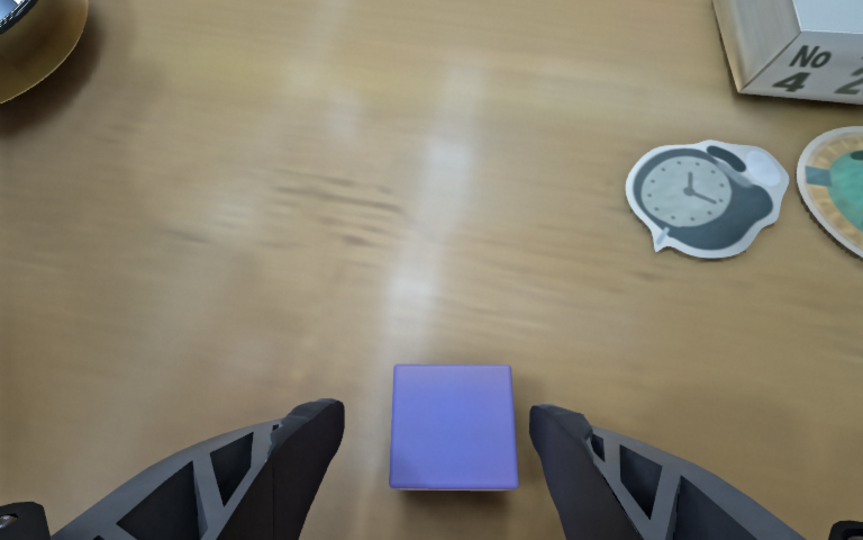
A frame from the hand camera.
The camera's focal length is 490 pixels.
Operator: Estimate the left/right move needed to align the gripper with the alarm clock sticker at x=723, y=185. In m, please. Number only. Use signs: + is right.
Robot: 0.106
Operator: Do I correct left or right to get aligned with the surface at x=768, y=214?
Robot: right
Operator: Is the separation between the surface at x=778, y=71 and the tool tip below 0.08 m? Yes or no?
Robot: no
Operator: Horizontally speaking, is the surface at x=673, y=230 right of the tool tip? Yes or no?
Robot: yes
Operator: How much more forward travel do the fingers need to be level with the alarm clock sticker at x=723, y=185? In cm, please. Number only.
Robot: 7.2
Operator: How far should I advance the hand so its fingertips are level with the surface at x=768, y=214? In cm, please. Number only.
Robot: 6.4
